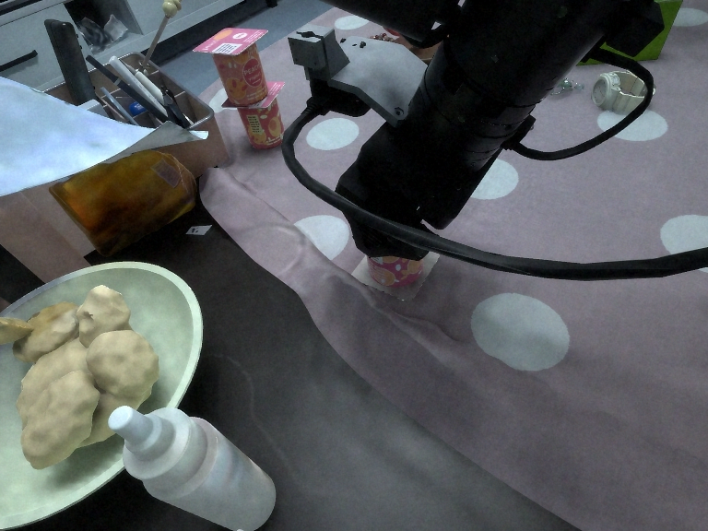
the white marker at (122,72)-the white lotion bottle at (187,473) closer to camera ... white lotion bottle
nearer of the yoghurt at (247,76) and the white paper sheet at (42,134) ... white paper sheet
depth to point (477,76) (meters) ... 0.176
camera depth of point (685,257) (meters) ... 0.107
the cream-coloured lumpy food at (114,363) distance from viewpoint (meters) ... 0.260
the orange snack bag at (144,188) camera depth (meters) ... 0.380
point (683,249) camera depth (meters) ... 0.346
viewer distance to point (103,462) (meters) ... 0.276
